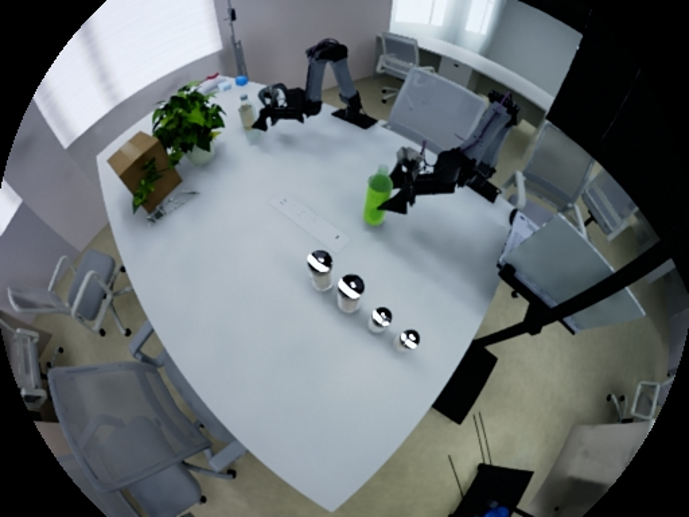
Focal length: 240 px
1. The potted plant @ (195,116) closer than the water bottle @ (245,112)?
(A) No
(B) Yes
(B)
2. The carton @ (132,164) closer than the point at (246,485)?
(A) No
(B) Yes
(B)
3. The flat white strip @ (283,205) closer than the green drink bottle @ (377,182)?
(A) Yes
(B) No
(B)
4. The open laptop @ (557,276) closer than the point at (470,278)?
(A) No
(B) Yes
(B)
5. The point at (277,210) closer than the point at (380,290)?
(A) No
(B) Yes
(A)
